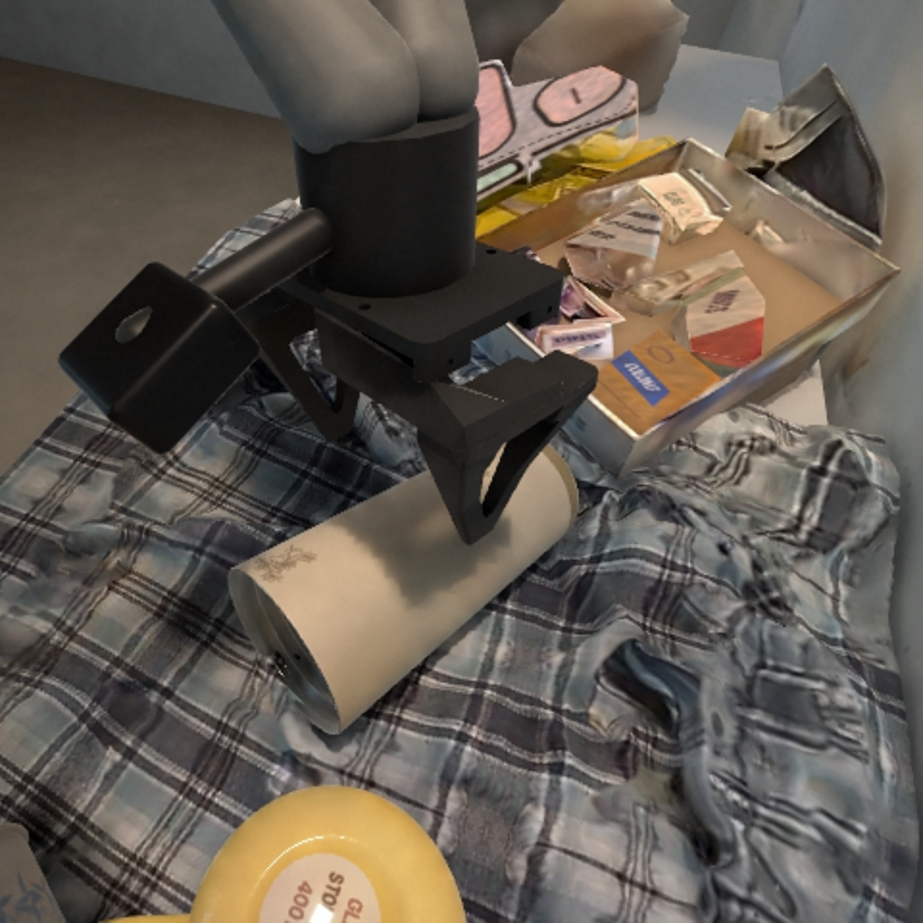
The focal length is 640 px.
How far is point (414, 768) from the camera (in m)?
0.293
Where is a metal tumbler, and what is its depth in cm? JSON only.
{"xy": [375, 598], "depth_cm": 26.5}
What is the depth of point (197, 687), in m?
0.315
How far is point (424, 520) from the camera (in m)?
0.293
